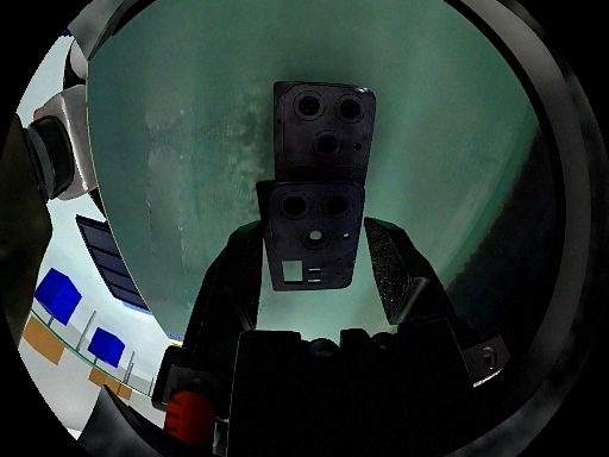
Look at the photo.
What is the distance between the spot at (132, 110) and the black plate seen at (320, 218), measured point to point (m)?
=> 0.15 m
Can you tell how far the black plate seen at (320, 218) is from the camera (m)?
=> 0.10 m
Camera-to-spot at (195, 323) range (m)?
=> 0.05 m
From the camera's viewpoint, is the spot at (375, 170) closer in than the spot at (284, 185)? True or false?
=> false
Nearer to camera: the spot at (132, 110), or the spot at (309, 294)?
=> the spot at (132, 110)
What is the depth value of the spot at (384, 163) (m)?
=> 0.13 m
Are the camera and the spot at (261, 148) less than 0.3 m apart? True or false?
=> true
